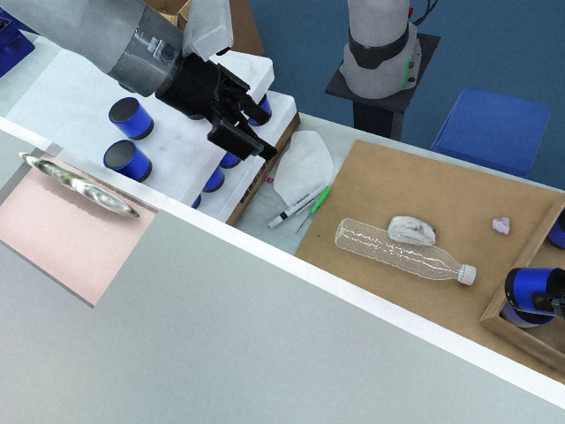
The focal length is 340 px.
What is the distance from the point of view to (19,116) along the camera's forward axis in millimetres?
747

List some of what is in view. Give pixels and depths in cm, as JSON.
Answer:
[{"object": "speaker", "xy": [136, 120], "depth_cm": 59.9}, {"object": "white paper sheet", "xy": [304, 148], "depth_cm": 78.5}, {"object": "white marker pen", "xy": [314, 192], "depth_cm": 72.5}, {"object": "clear water bottle", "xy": [416, 261], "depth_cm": 58.3}]

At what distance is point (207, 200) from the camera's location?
667 mm

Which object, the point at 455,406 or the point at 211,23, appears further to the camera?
the point at 211,23

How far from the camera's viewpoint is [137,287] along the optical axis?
0.742 ft

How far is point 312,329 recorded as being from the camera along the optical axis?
192 mm

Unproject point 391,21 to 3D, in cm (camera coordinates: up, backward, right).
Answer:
(34.6, -62.5, 19.8)

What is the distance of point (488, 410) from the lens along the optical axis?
0.161 metres

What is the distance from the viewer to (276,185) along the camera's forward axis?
2.497 feet

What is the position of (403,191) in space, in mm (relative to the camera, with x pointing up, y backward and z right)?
(42, -696, 244)

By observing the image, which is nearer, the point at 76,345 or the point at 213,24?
the point at 76,345

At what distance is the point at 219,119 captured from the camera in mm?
423

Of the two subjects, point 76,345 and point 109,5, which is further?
point 109,5

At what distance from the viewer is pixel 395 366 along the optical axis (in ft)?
0.579

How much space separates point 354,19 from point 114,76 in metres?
0.473

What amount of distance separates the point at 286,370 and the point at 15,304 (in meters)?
0.198

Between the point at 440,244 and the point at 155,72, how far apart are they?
0.548 m

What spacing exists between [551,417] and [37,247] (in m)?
0.339
